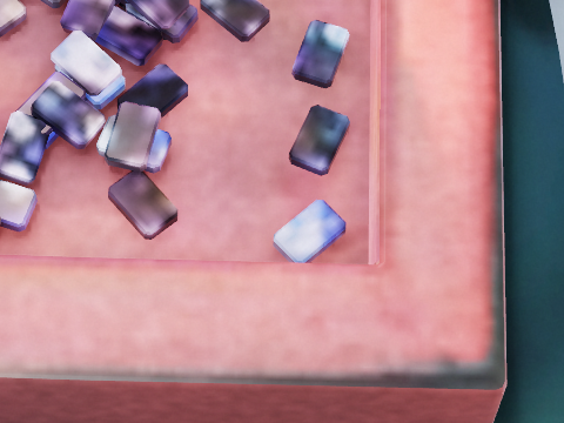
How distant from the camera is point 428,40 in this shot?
0.521m

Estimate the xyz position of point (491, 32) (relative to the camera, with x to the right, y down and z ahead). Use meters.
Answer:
(0.042, -0.036, 0.523)

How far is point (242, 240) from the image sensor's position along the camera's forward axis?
516 millimetres

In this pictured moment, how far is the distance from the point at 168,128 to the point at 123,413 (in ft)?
0.203

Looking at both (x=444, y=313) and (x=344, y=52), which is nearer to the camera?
(x=444, y=313)

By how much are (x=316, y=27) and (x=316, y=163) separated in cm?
3.1

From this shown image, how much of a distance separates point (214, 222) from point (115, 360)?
4.3 cm

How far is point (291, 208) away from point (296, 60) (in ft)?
0.107

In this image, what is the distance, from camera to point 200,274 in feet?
1.628

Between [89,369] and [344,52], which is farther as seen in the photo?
[344,52]

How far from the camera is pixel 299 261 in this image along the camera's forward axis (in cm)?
51.1

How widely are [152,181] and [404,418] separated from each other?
0.070 metres

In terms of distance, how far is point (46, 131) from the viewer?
51.7 centimetres

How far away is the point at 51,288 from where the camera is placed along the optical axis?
0.494 metres

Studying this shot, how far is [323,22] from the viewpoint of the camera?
53.5 cm

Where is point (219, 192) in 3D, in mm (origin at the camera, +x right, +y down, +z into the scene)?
(-13, -4, 520)

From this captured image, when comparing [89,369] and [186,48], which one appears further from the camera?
[186,48]

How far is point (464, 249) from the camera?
50.1cm

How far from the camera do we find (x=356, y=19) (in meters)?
0.539

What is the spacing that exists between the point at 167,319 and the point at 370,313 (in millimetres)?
39

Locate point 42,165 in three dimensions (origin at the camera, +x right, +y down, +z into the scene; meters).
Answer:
(-0.048, -0.009, 0.522)
